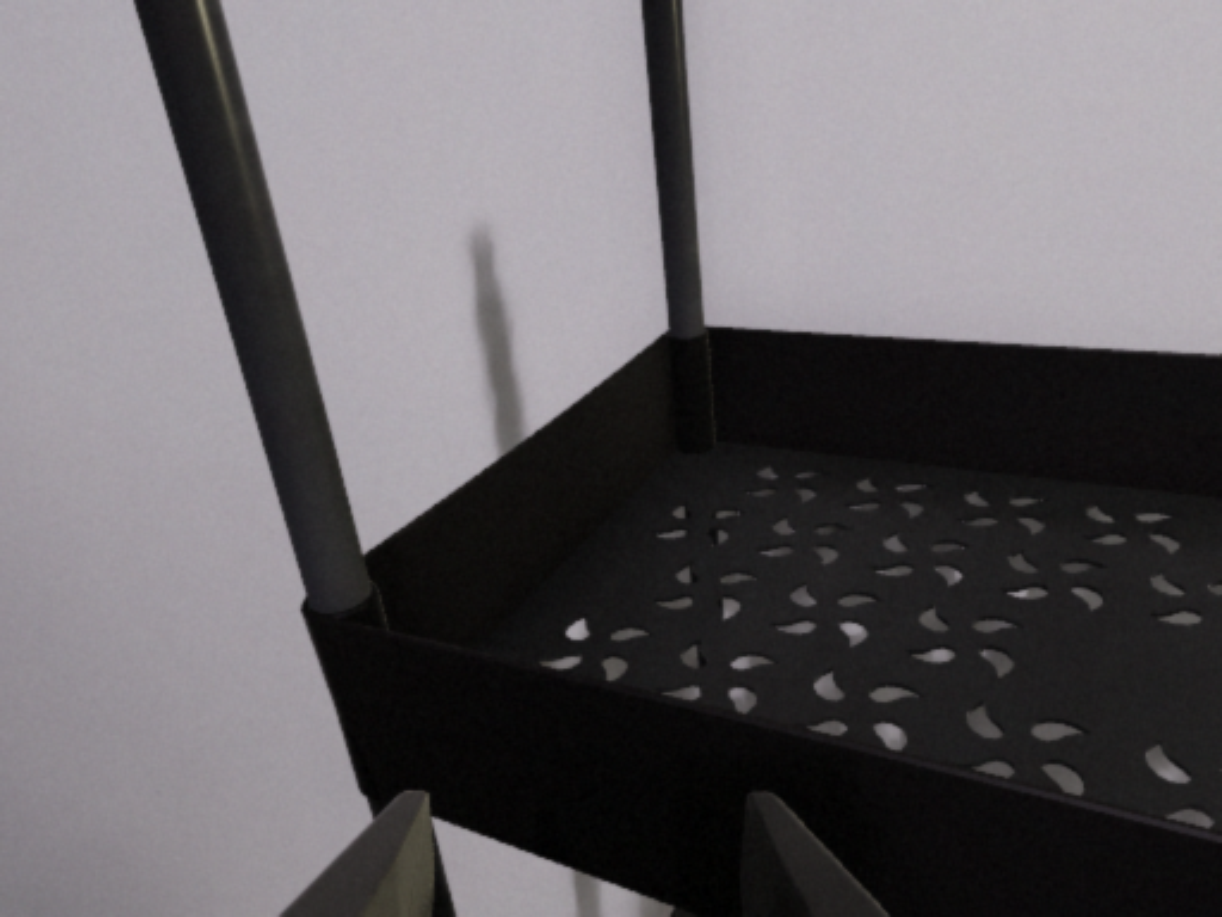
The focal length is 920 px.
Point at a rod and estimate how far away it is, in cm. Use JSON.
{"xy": [282, 397], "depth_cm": 16.5}
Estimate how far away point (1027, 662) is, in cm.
21.5
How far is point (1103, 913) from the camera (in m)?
0.127
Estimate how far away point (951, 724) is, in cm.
19.9
